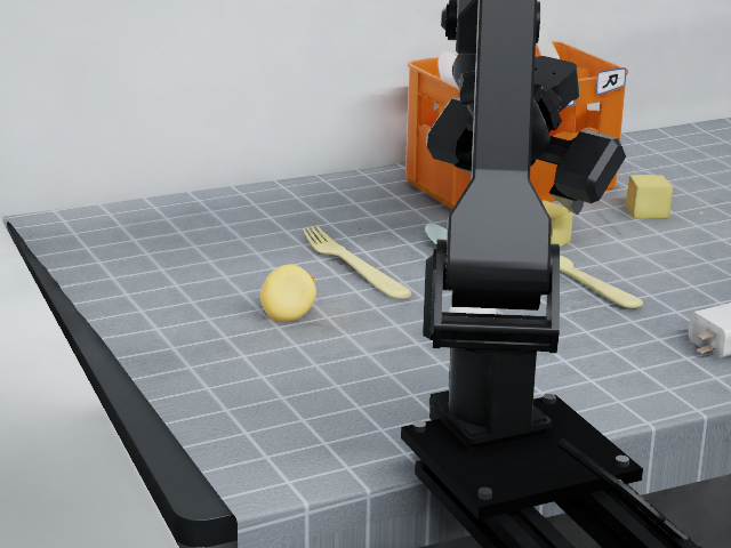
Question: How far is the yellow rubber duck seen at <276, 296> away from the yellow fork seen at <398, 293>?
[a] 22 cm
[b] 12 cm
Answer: [b]

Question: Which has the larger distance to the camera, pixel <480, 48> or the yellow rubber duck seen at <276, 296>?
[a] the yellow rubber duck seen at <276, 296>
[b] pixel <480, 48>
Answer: [a]

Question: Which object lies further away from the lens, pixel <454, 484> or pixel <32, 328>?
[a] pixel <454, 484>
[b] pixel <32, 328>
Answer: [b]

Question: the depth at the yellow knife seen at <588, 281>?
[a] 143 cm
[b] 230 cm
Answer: [a]

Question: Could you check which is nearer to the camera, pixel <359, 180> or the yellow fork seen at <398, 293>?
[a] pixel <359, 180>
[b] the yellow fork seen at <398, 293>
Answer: [b]

